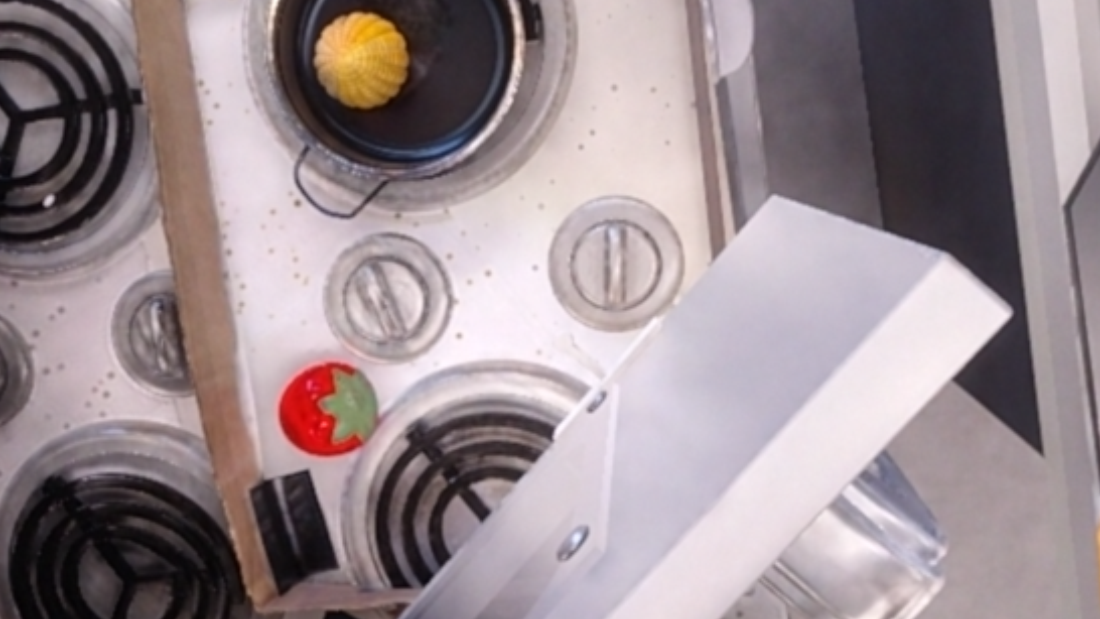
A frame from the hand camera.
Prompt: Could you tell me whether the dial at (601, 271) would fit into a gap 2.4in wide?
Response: yes

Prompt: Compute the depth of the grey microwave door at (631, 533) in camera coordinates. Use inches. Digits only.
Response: 5.9

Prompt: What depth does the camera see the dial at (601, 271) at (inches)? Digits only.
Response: 20.3

